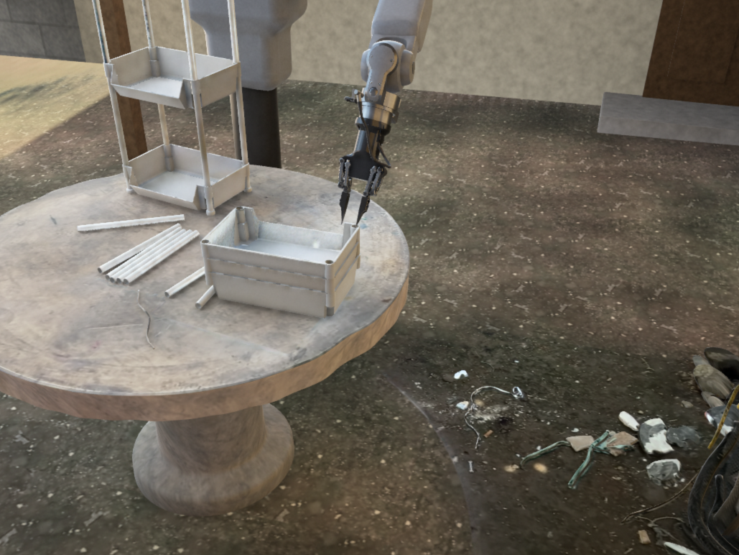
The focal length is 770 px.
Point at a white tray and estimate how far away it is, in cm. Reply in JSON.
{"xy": [215, 81], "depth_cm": 174.0}
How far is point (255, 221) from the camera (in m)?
1.623
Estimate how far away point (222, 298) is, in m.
1.552
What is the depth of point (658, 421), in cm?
215.3
